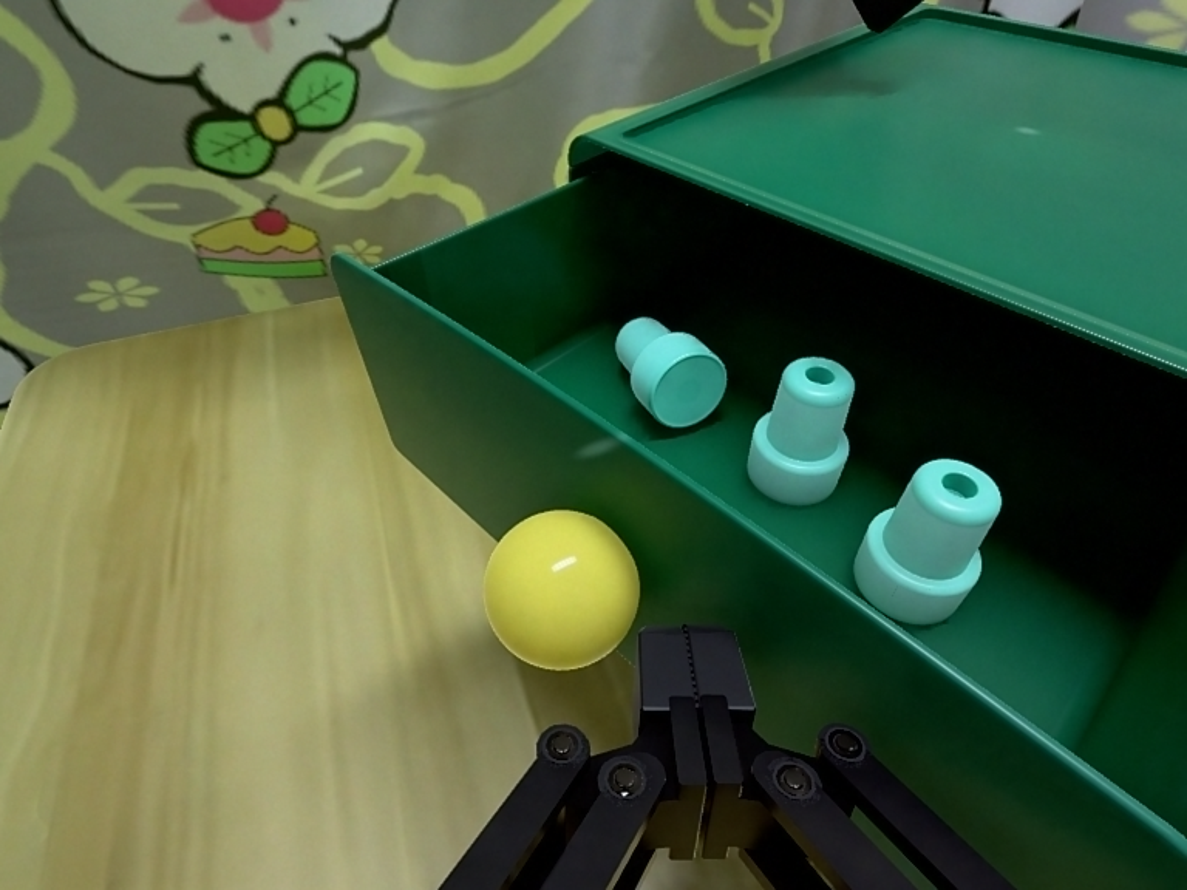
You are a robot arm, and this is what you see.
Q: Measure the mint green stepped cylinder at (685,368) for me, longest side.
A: 41 mm
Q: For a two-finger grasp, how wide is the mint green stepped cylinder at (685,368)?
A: 25 mm
